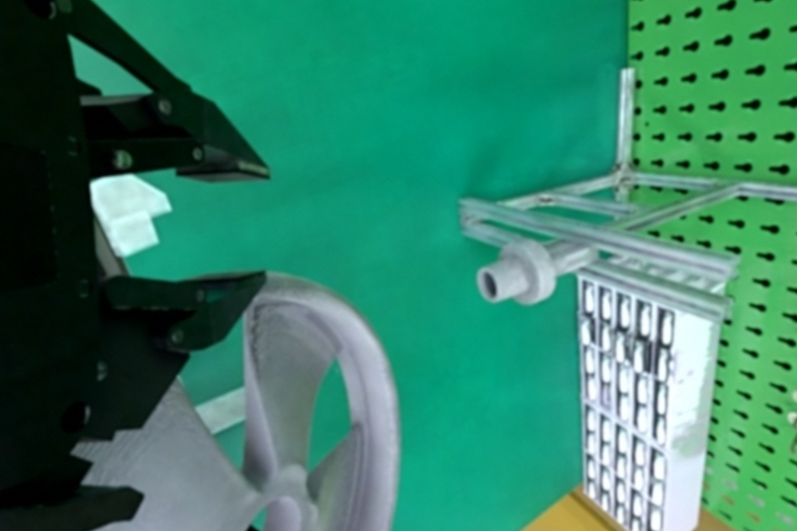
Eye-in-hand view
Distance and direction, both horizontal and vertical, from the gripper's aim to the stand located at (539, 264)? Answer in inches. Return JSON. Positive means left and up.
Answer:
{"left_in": -6.3, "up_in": -1.6}
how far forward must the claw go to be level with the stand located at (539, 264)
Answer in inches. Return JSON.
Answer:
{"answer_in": 9.7}
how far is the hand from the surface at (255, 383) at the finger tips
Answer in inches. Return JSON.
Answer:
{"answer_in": 4.3}
